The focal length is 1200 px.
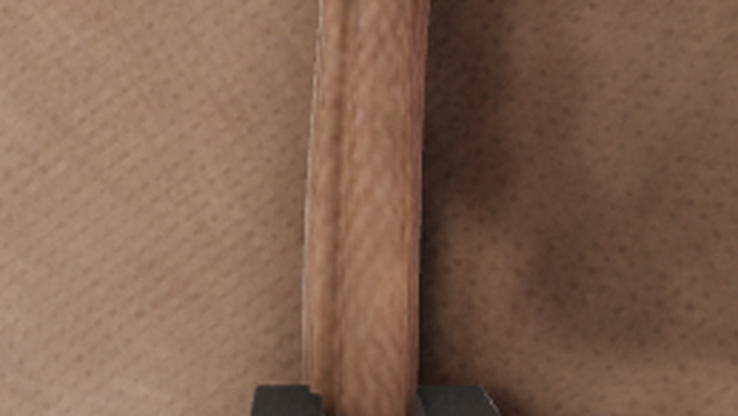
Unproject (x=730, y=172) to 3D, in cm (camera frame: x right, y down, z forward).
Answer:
(4.1, -0.4, 14.1)

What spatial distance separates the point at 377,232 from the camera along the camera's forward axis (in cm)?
13.2

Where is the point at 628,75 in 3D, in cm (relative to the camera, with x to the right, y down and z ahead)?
(3.0, -1.6, 14.4)

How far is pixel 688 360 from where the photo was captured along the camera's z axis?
0.465ft

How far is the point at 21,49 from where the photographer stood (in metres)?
0.157

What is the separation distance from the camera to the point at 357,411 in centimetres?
13.0

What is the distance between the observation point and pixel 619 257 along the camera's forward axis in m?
0.144

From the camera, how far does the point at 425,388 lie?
0.134 m

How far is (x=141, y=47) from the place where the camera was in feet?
0.517

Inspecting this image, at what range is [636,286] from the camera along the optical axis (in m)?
0.144

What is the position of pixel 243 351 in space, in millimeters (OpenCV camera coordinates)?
(-16, 18, 151)

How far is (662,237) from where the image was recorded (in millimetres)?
143
